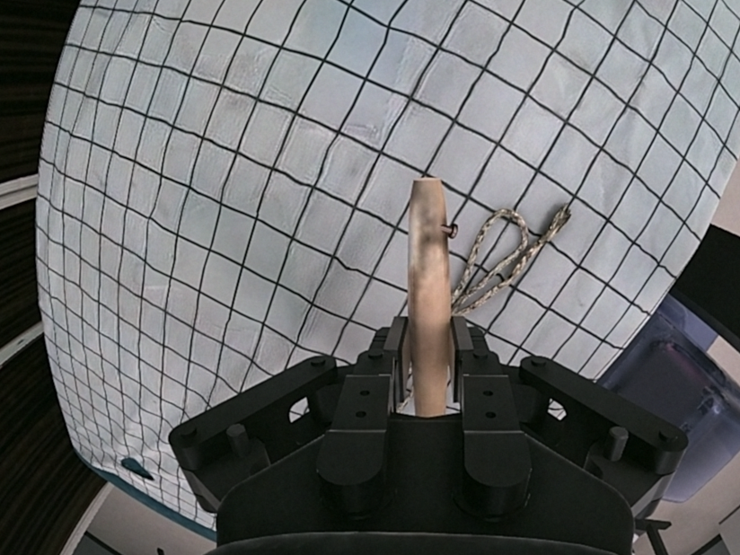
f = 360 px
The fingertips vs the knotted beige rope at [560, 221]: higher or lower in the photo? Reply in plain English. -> The fingertips are lower in the photo.
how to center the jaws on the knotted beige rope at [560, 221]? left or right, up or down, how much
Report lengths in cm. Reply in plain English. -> It needs 10.6 cm right and 4.3 cm up.
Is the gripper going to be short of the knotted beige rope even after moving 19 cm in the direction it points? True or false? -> false
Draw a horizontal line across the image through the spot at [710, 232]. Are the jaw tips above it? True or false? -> False.
